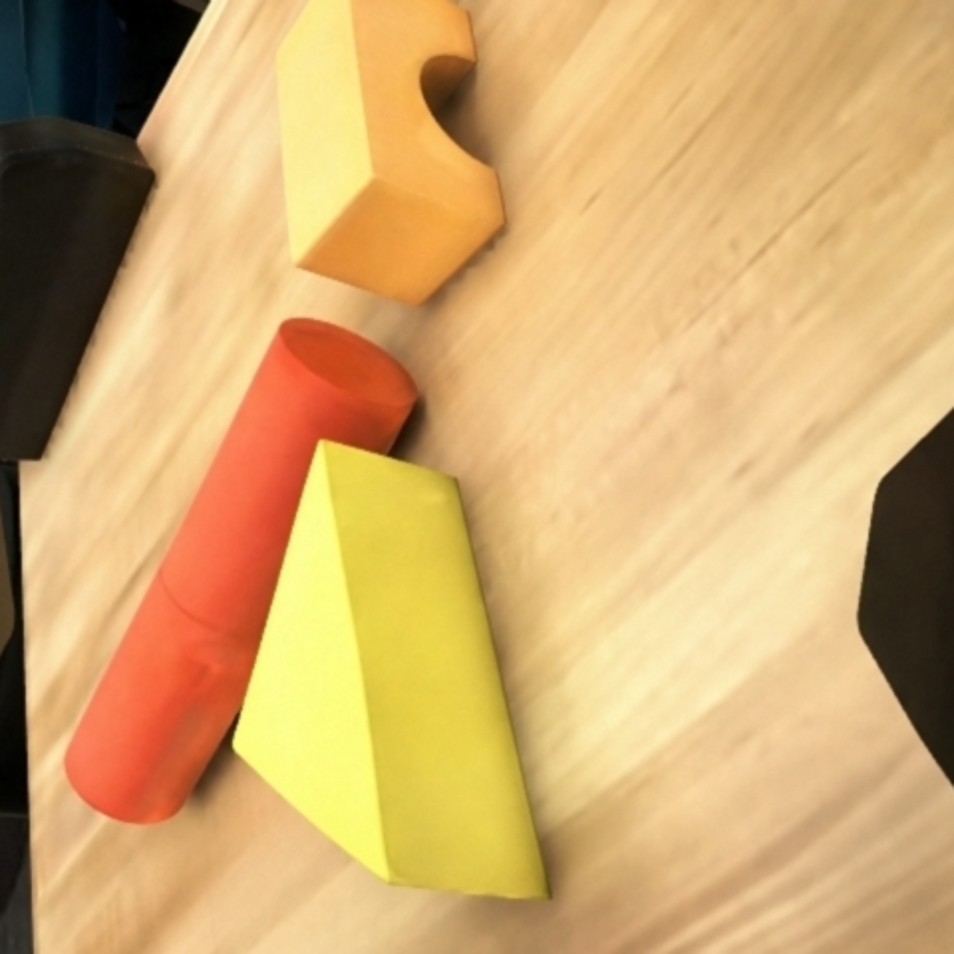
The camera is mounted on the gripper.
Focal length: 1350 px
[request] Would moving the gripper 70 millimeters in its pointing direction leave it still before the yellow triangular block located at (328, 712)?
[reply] Yes.
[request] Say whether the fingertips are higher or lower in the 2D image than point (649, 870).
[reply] Higher.
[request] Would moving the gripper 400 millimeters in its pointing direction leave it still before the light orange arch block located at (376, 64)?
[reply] No.
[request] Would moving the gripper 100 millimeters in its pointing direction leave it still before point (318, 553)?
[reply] Yes.
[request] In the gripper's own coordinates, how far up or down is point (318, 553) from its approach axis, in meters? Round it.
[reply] 0.09 meters down.
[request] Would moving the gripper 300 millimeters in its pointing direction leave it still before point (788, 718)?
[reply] No.
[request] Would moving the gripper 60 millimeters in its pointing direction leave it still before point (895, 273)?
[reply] Yes.
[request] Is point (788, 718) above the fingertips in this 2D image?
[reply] No.
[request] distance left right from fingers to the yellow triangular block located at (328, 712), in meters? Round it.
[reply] 0.02 meters left.
